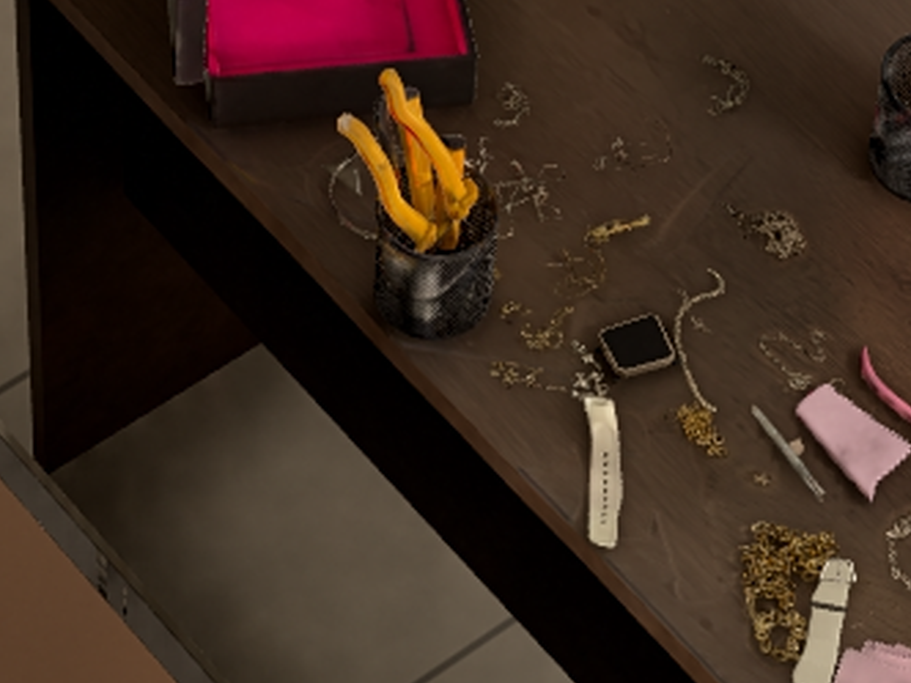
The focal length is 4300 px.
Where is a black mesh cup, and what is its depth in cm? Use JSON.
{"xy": [421, 305], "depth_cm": 288.4}
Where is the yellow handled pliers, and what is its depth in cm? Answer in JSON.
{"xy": [404, 113], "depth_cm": 279.6}
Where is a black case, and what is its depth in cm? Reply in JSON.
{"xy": [303, 28], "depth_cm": 304.3}
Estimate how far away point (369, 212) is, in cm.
297.9
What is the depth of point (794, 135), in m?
3.05
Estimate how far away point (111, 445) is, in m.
3.72
